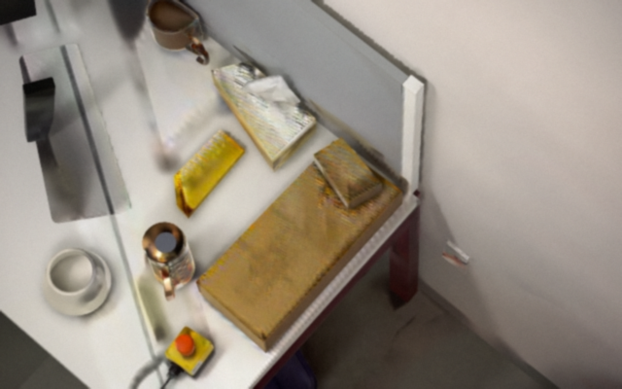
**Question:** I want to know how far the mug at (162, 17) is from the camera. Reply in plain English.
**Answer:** The photo places the mug at (162, 17) at a depth of 4.16 metres.

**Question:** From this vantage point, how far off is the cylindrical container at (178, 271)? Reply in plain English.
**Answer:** From the lens, the cylindrical container at (178, 271) is about 3.95 metres away.

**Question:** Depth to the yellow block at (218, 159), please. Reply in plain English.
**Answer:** The z-distance from the camera to the yellow block at (218, 159) is 4.11 metres.

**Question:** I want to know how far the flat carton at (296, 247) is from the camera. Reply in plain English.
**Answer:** The flat carton at (296, 247) lies at roughly 3.97 metres from the camera.

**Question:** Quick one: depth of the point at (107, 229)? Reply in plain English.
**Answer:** The point at (107, 229) lies at roughly 4.08 metres from the camera.

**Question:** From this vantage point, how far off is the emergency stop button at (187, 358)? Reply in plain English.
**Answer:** The depth of the emergency stop button at (187, 358) is 3.91 metres.

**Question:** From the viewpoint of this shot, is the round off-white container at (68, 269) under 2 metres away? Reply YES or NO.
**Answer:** NO

